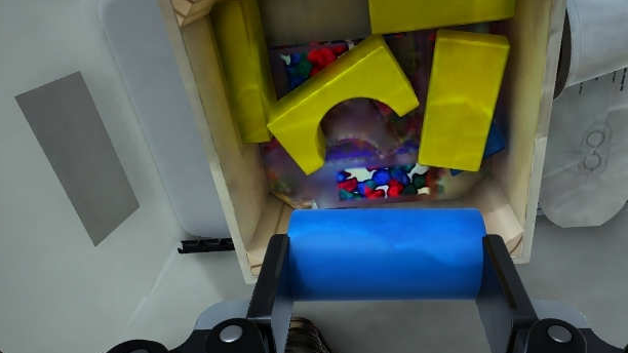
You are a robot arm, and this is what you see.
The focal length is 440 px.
Along the viewing direction, how far away is the yellow block at [476, 80]? I need it in m. Just the number.
0.181

farther from camera: the blue cylinder at [386, 266] or the yellow arch at [366, 71]?
yellow arch

Who is nearer to the camera, the point at [266, 209] or the point at [558, 80]?
point at [558, 80]

